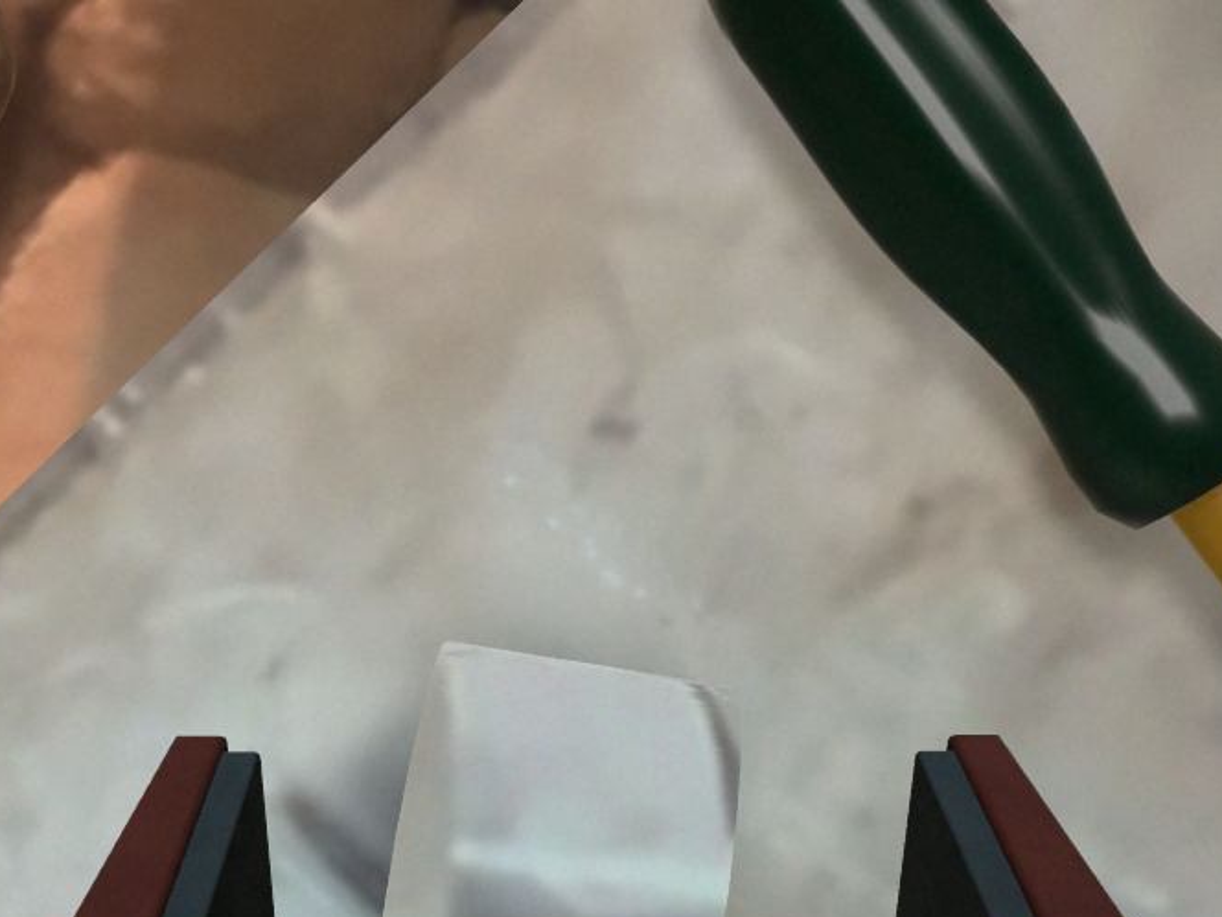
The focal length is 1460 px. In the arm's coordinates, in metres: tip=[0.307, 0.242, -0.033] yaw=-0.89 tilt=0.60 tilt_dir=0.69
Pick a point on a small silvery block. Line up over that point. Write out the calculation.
Small silvery block: at (516, 779)
Where the gripper would land: (579, 817)
Error right in the picture ~ -0.007 m
Error up in the picture ~ 0.004 m
Picture right, in the arm's axes = (cos(yaw), sin(yaw)) = (cos(-0.89), sin(-0.89)) = (0.629, -0.777)
Picture up, in the arm's axes = (-sin(yaw), cos(yaw)) = (0.777, 0.629)
Move = error right * picture right + error up * picture up = -0.007 * (0.629, -0.777) + 0.004 * (0.777, 0.629) = (-0.001, 0.008) m
New position = tip + move = (0.307, 0.242) + (-0.001, 0.008) = (0.306, 0.250) m
Distance to move = sqrt((-0.001)**2 + 0.008**2) = 0.008 m
Lined up already (within 0.02 m)? 0.008 < 0.02, so yes
